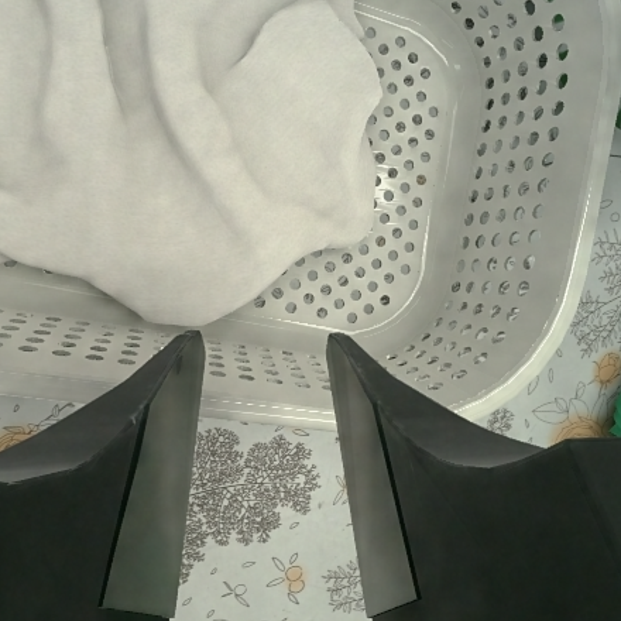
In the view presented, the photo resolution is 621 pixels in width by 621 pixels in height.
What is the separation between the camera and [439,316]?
11.76 inches

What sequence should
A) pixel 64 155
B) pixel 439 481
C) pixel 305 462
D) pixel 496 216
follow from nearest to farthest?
1. pixel 439 481
2. pixel 64 155
3. pixel 496 216
4. pixel 305 462

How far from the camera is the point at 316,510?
0.308 m

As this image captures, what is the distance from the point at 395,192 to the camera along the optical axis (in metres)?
0.304

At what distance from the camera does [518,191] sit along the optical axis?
26.8 centimetres

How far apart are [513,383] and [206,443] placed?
0.160m

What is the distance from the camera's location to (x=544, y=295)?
0.242 m

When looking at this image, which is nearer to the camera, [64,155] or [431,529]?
[431,529]

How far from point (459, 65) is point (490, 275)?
0.410ft

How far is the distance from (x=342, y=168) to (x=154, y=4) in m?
0.119

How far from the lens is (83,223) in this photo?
24.3 centimetres

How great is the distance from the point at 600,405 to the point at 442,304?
0.464 feet

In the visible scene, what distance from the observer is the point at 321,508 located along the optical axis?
308mm

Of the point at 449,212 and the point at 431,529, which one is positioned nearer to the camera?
the point at 431,529

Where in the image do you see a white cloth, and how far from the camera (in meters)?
(260,110), 0.274 meters

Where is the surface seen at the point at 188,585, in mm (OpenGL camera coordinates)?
(-68, -152, -291)

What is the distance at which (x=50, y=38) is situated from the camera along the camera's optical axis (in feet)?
0.791

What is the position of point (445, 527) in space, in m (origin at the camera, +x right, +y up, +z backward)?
(0.016, -0.026, -0.064)
